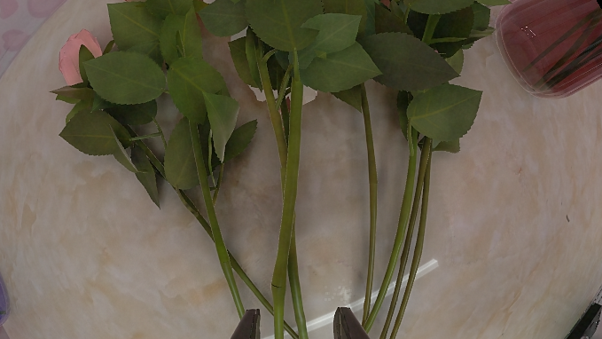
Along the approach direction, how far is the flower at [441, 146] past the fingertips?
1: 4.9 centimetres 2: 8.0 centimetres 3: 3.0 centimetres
2

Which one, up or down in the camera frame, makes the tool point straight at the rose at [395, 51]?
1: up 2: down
1

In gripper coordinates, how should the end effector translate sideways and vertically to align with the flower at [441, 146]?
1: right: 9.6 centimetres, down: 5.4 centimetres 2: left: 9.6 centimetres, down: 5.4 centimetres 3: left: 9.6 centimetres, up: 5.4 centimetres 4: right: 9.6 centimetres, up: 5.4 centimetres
4

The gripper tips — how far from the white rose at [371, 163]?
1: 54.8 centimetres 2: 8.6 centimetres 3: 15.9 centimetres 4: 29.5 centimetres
2

